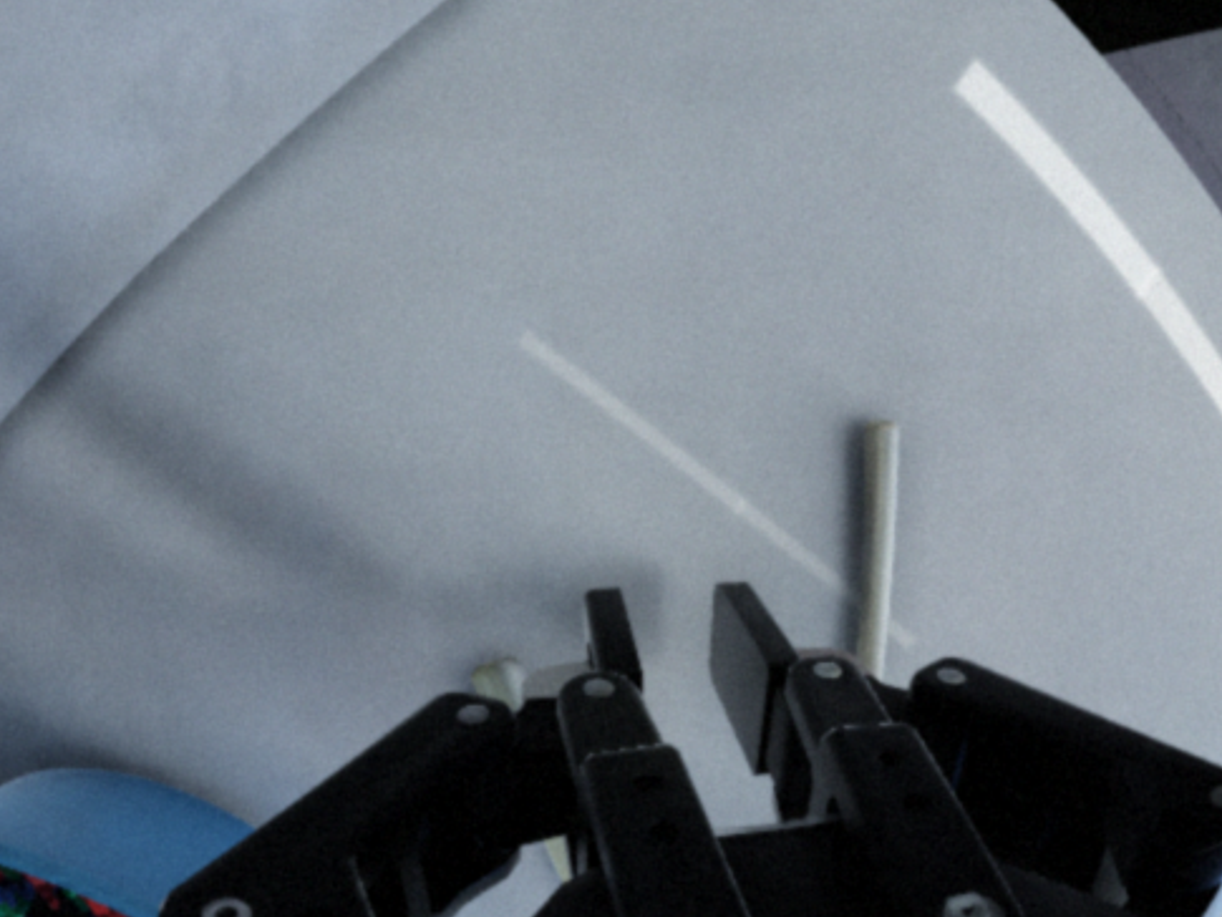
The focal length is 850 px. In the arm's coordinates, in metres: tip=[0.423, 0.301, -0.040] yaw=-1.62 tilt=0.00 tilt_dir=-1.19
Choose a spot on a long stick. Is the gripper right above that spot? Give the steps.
Long stick: at (875, 535)
Where the gripper would land: (652, 599)
Gap right in the image: about 0.047 m
Gap up in the image: about 0.015 m
Image right, in the arm's axes = (cos(yaw), sin(yaw)) = (cos(-1.62), sin(-1.62)) = (-0.049, -0.999)
Image up, in the arm's axes = (-sin(yaw), cos(yaw)) = (0.999, -0.049)
Move = gap right * image right + gap up * image up = 0.047 * (-0.049, -0.999) + 0.015 * (0.999, -0.049) = (0.013, -0.048) m
Goal = tip + move = (0.423, 0.301) + (0.013, -0.048) = (0.436, 0.253) m
Length of the move = sqrt(0.013^2 + (-0.048)^2) = 0.050 m
Lined up (within 0.02 m)? 0.050 >= 0.02, so no
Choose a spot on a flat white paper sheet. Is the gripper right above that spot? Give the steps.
Flat white paper sheet: at (185, 6)
Where the gripper would land: (652, 599)
Gap right in the image: about -0.093 m
Gap up in the image: about 0.130 m
Image right, in the arm's axes = (cos(yaw), sin(yaw)) = (cos(-1.62), sin(-1.62)) = (-0.049, -0.999)
Image up, in the arm's axes = (-sin(yaw), cos(yaw)) = (0.999, -0.049)
Move = gap right * image right + gap up * image up = -0.093 * (-0.049, -0.999) + 0.130 * (0.999, -0.049) = (0.134, 0.087) m
Goal = tip + move = (0.423, 0.301) + (0.134, 0.087) = (0.557, 0.388) m
Length of the move = sqrt(0.134^2 + 0.087^2) = 0.160 m
Lined up (within 0.02 m)? 0.160 >= 0.02, so no
